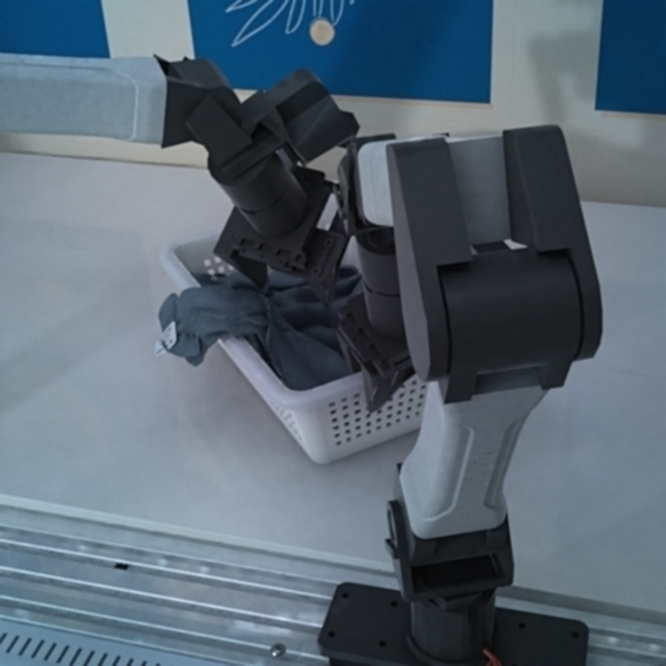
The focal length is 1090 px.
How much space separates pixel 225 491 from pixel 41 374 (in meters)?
0.294

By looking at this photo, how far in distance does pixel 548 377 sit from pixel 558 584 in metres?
0.373

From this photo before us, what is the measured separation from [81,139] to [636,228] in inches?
32.34

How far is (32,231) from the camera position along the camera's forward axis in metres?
1.450

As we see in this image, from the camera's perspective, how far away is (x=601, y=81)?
1.353 m

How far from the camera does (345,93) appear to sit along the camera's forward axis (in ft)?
4.803

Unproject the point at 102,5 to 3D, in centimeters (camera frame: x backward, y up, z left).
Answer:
(-149.8, 45.2, 31.8)

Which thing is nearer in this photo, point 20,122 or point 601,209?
point 20,122

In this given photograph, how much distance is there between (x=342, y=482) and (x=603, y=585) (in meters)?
0.252

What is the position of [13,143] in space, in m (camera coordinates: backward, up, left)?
(-1.676, 0.293, 0.493)

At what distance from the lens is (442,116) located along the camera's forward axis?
1.442 meters

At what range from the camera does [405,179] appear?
0.547m

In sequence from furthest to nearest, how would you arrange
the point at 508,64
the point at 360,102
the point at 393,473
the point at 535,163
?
the point at 360,102, the point at 508,64, the point at 393,473, the point at 535,163

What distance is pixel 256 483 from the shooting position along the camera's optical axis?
100.9 cm

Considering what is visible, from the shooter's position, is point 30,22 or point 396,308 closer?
point 396,308

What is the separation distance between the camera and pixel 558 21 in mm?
1327

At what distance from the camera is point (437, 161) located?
0.551 meters

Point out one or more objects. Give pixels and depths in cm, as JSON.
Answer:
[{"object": "white plastic basket", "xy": [309, 418], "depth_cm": 96.8}]
